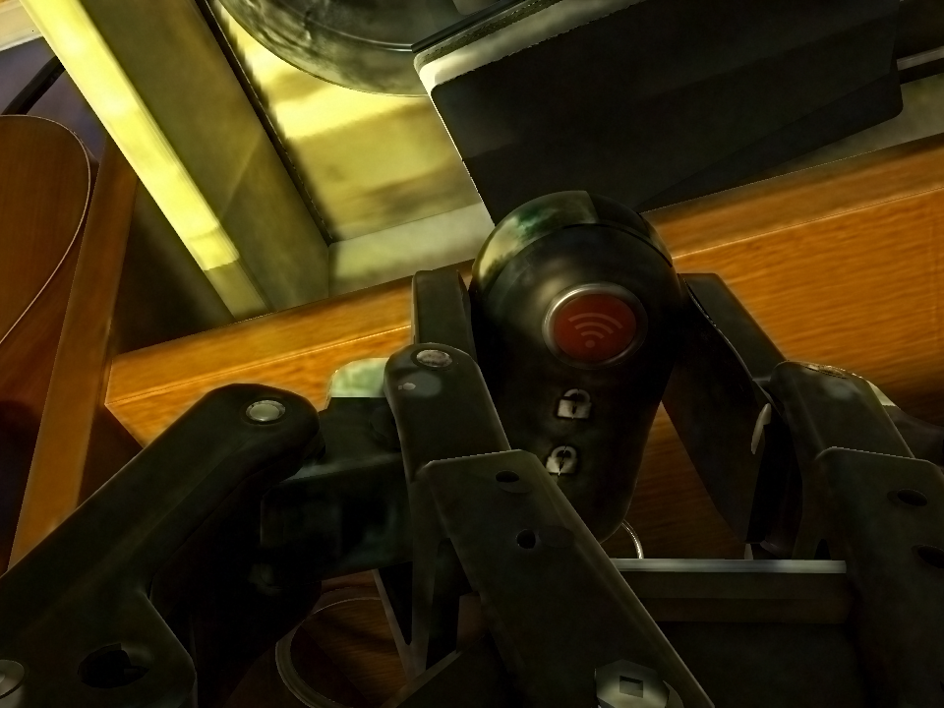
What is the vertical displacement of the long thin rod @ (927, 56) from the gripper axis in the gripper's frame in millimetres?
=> 7 mm up
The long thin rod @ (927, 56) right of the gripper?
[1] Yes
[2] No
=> [1] Yes
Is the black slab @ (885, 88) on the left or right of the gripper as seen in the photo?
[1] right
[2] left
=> [1] right
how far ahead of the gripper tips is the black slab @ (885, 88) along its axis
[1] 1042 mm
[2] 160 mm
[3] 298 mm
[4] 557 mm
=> [2] 160 mm
